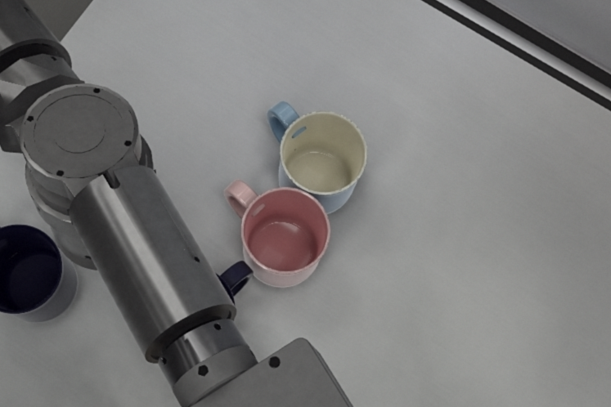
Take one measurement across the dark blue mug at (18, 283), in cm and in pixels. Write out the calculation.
Real span ≈ 8.2 cm
Endpoints: (11, 315), (33, 226)
Apparent span = √((33 − 11)² + (315 − 226)²) = 92 px
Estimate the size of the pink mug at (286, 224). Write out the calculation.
Real span ≈ 8.0 cm
Endpoints: (242, 239), (326, 212)
Apparent span = √((326 − 242)² + (239 − 212)²) = 88 px
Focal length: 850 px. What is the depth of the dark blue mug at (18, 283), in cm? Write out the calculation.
Distance from the camera = focal length × real span / apparent span = 850 × 8.2 / 92 = 75.8 cm
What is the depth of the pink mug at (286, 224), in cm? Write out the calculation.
Distance from the camera = focal length × real span / apparent span = 850 × 8.0 / 88 = 77.3 cm
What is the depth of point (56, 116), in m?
0.453
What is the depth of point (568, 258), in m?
0.865
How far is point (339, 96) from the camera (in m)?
0.891
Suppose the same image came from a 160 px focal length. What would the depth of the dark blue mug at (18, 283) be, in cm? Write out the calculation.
Distance from the camera = focal length × real span / apparent span = 160 × 8.2 / 92 = 14.3 cm
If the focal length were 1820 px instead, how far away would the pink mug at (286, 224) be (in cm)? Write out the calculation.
Distance from the camera = focal length × real span / apparent span = 1820 × 8.0 / 88 = 165.5 cm
